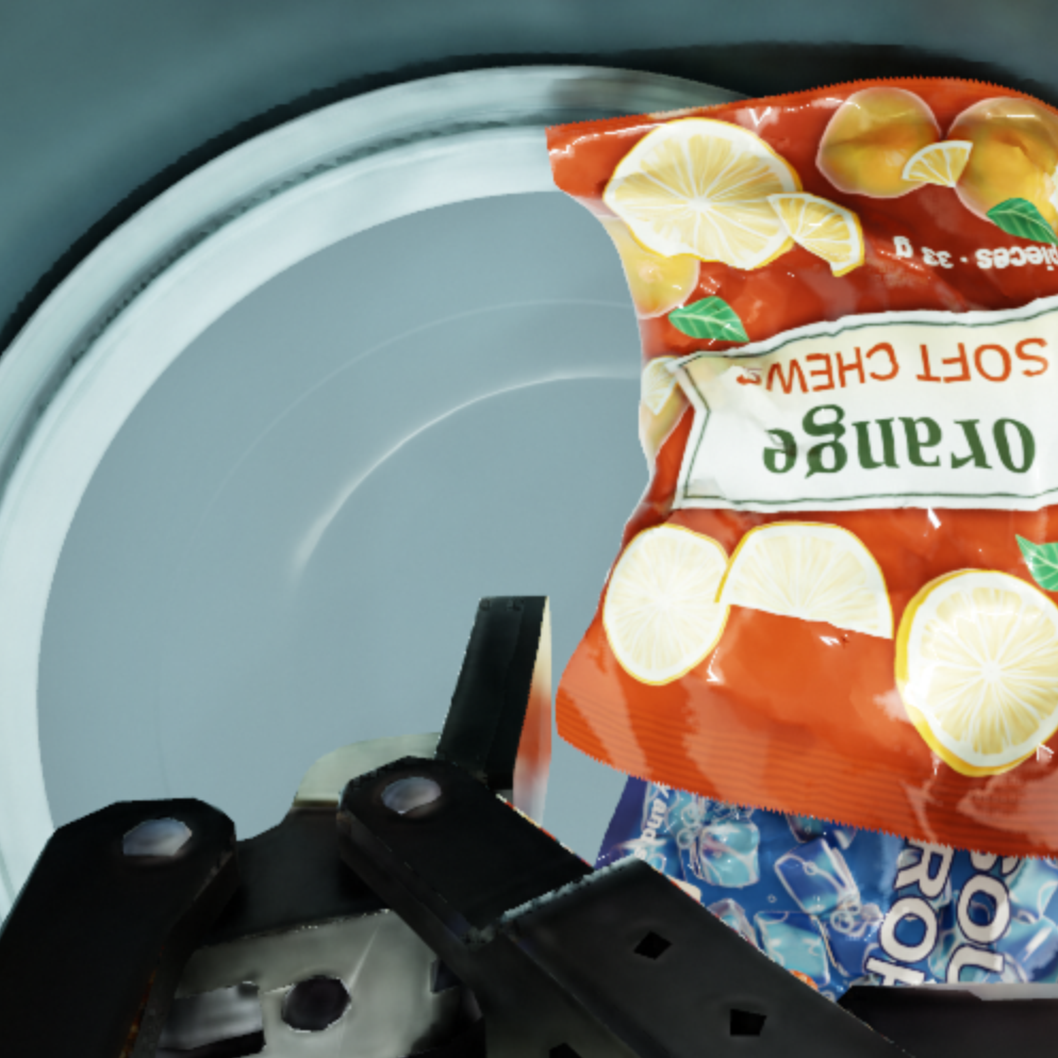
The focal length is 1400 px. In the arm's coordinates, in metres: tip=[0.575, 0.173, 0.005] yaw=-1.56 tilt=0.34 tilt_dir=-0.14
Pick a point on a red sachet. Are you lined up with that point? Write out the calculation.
Red sachet: pixel (888, 392)
Going straight down, the gripper lands at: (823, 574)
Gap right in the image ≈ 0.009 m
Gap up in the image ≈ 0.030 m
Image right, in the arm's axes = (cos(yaw), sin(yaw)) = (cos(-1.56), sin(-1.56)) = (0.011, -1.000)
Image up, in the arm's axes = (-sin(yaw), cos(yaw)) = (1.000, 0.011)
Move = gap right * image right + gap up * image up = 0.009 * (0.011, -1.000) + 0.030 * (1.000, 0.011) = (0.030, -0.009) m
New position = tip + move = (0.575, 0.173) + (0.030, -0.009) = (0.605, 0.164) m
Length of the move = sqrt(0.030^2 + (-0.009)^2) = 0.031 m
Lined up (within 0.02 m)? 0.031 >= 0.02, so no
